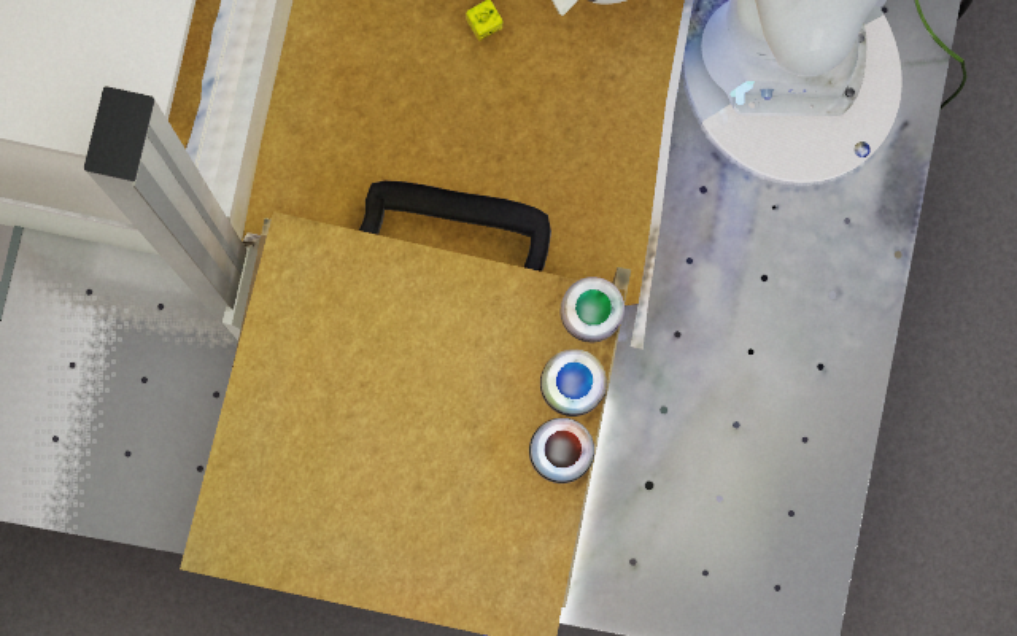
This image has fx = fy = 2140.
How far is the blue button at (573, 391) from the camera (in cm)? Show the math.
Actual span ~ 7.2 cm
Edge pixels: (573, 349), (573, 416)
Span in pixels = 416 - 349 = 67 px
Distance from the camera = focal length * actual span / span in pixels = 2140 * 7.2 / 67 = 230.0 cm
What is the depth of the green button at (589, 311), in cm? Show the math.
Actual span ~ 7.2 cm
Edge pixels: (569, 332), (615, 286)
Span in pixels = sqrt((615 - 569)**2 + (332 - 286)**2) = 65 px
Distance from the camera = focal length * actual span / span in pixels = 2140 * 7.2 / 65 = 237.0 cm
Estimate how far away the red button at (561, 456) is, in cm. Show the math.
Actual span ~ 7.0 cm
Edge pixels: (561, 418), (561, 482)
Span in pixels = 482 - 418 = 64 px
Distance from the camera = focal length * actual span / span in pixels = 2140 * 7.0 / 64 = 234.1 cm
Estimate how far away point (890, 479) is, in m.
3.61
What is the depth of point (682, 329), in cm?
281.2
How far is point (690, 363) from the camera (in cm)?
280.7
